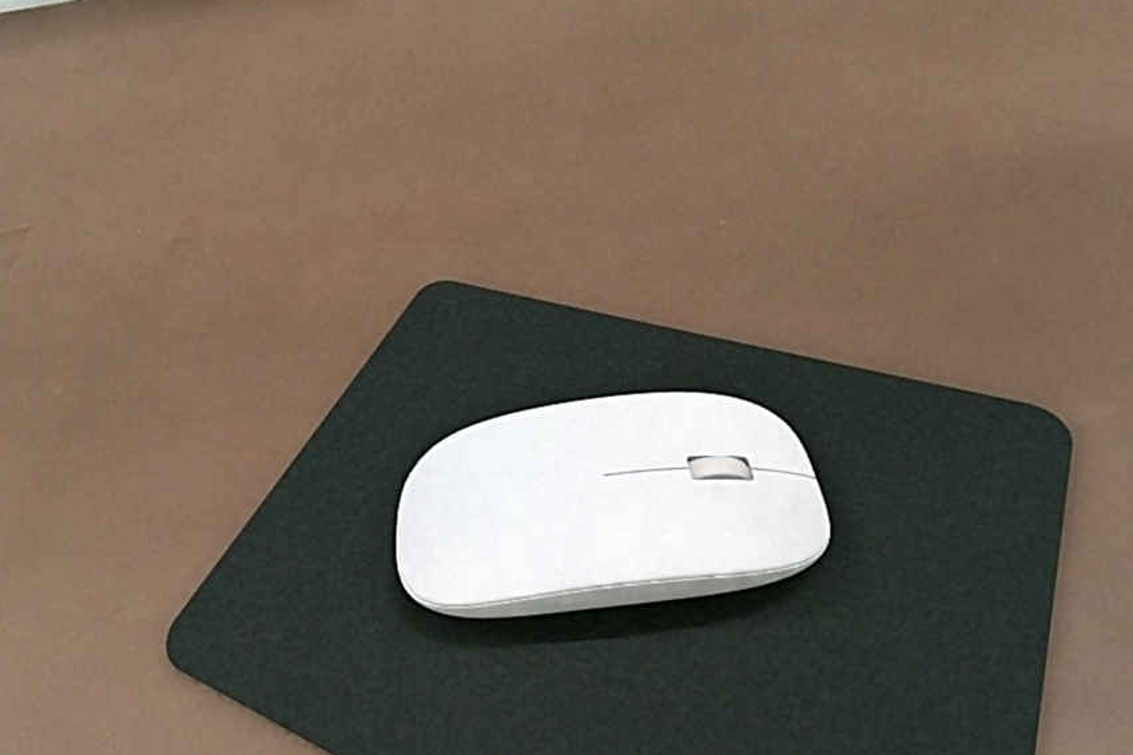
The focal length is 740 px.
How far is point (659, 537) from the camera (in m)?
0.175
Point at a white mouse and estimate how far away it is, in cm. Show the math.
Pixel: (497, 496)
Edges: (397, 525), (816, 478)
Apparent size = √((816 − 397)² + (525 − 478)²) = 422 px
True size ≈ 11.0 cm
Depth = focal length × true size ÷ apparent size = 740 × 11.0 ÷ 422 = 19.3 cm
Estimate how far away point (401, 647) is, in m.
0.197
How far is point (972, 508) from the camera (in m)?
0.191
